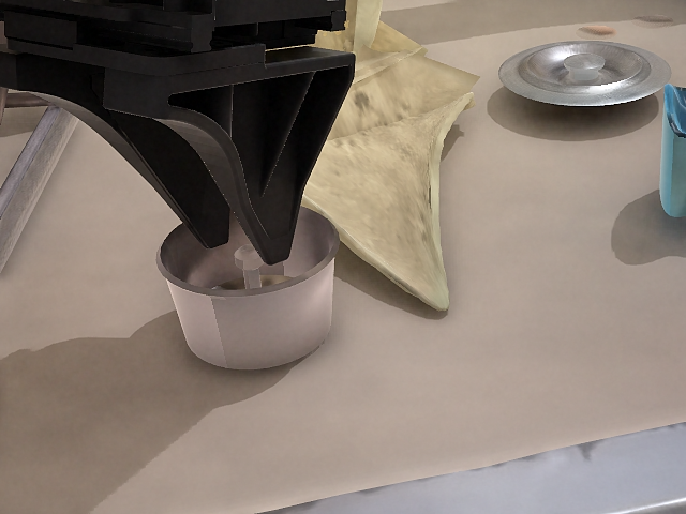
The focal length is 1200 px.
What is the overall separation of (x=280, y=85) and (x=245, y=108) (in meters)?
0.015

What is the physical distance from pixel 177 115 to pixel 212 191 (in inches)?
4.19

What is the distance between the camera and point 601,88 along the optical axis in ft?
1.918

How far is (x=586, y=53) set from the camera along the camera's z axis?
632 mm

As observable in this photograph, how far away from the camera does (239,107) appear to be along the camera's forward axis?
38.4 centimetres

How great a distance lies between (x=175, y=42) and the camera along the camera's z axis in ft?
1.069

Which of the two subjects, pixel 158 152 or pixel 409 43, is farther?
pixel 409 43

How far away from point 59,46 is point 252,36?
0.066 m

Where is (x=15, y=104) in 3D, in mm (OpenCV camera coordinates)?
(-175, -81, 640)

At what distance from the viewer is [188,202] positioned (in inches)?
16.79

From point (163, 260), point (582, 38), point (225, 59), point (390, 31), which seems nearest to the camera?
point (225, 59)

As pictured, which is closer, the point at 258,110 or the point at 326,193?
the point at 258,110

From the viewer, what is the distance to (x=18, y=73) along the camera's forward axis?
0.352m

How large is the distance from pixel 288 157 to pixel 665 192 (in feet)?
0.549

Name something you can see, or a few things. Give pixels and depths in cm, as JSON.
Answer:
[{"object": "round steel cap", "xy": [552, 72], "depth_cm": 62.0}]

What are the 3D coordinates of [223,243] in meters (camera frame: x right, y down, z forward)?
(-0.045, -0.005, 0.449)

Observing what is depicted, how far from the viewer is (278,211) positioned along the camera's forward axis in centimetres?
42.1

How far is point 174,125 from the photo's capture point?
0.357 m
